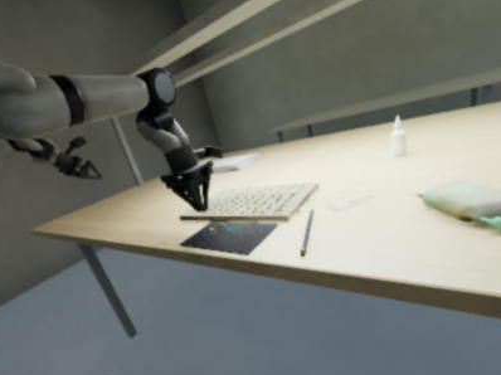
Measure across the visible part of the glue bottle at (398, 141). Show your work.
True span: about 10.5 cm
Edges: (398, 115), (398, 157)
Apparent span = 157 - 115 = 42 px
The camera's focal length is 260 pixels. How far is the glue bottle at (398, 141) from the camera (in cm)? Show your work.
Distance = focal length * true span / apparent span = 260 * 10.5 / 42 = 65.0 cm
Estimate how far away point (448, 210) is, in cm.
35.7
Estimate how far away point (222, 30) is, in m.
0.697
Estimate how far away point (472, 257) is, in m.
0.281
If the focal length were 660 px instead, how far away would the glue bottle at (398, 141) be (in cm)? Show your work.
Distance = focal length * true span / apparent span = 660 * 10.5 / 42 = 165.0 cm
